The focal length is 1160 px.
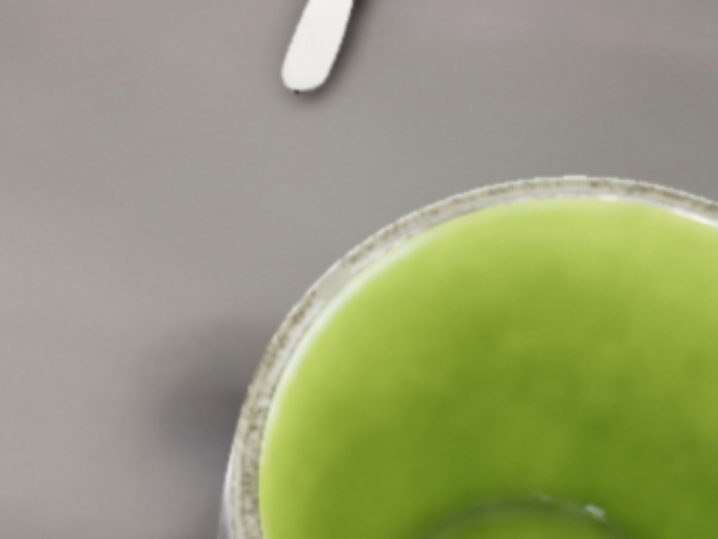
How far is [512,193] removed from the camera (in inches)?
6.66

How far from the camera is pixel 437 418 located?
0.239m

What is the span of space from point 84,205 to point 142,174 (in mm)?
18

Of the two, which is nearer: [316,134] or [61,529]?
[61,529]

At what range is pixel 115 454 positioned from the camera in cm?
27.3

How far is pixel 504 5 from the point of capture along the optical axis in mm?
337

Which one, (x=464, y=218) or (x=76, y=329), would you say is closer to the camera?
(x=464, y=218)

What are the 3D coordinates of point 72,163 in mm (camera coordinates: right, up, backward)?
(-80, 29, -320)

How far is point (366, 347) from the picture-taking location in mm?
202

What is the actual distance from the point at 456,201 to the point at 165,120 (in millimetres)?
174

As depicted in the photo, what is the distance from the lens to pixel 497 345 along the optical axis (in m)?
0.224

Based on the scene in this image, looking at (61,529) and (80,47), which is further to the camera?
(80,47)

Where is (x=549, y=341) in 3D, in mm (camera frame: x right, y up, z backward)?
(36, -14, -223)

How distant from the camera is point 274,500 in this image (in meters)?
0.204

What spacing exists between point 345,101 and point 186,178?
0.161 feet

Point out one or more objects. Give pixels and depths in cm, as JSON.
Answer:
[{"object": "mug", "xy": [533, 500], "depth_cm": 25.3}]

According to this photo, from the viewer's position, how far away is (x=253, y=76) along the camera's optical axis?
0.331 meters

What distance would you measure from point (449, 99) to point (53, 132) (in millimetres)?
112
